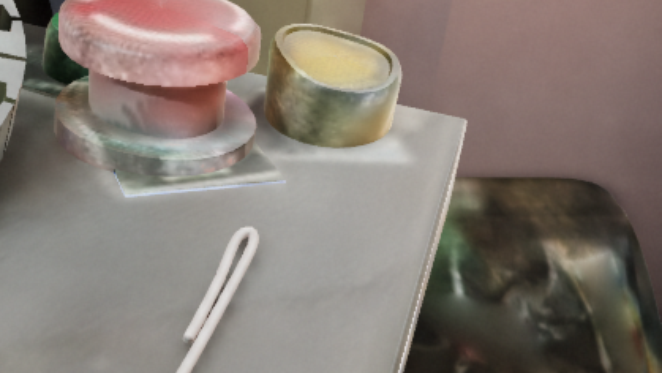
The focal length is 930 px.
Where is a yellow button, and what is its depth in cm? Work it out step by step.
Pixel: (304, 92)
Opposite edges: (267, 74), (396, 102)
Apparent span = sqrt((396 - 267)^2 + (102 - 74)^2) = 132 px
Actual span: about 2.9 cm
Depth = focal length * actual span / apparent span = 930 * 2.9 / 132 = 20.4 cm
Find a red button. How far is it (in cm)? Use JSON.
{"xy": [188, 45], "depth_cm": 17.1}
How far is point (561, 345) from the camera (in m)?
1.193
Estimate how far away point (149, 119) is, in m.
0.181
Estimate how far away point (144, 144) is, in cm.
18.0
